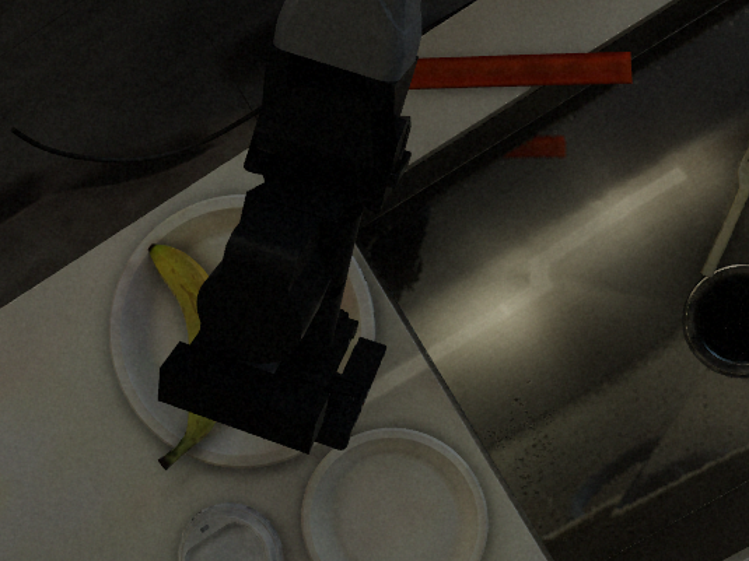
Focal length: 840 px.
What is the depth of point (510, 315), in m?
0.857
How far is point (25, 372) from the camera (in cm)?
75.0
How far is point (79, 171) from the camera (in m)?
1.658
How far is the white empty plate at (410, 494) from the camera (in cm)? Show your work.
Physical size ≈ 15.3 cm
Edges: (301, 521), (488, 521)
Apparent size = 488 − 301 = 187 px
Depth = focal length × physical size / apparent size = 840 × 15.3 / 187 = 68.7 cm
